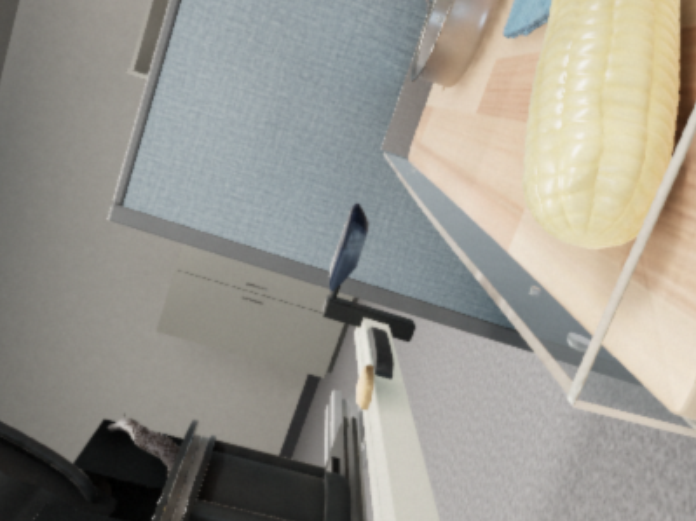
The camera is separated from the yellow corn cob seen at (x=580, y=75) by 4.5 in.
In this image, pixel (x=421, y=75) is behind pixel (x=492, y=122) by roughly 3.9 in.
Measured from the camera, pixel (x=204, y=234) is 21.4 in away.
